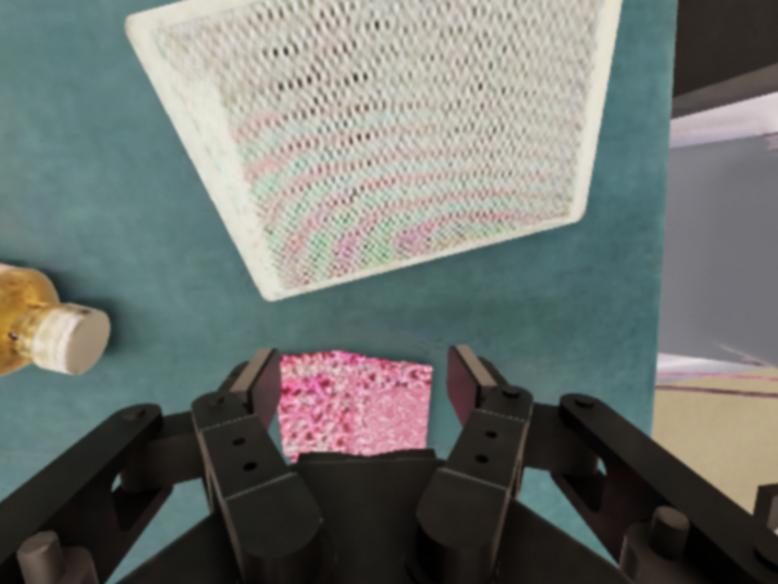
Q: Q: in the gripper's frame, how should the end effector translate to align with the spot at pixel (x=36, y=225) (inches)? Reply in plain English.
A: Aiming the tool tip at the spot at pixel (x=36, y=225) without moving forward requires 8.4 in to the left and 1.9 in up.
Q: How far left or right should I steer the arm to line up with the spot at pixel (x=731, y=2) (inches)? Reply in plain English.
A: The left/right gap between the gripper fingers and the spot at pixel (x=731, y=2) measures 11.7 in to the right.
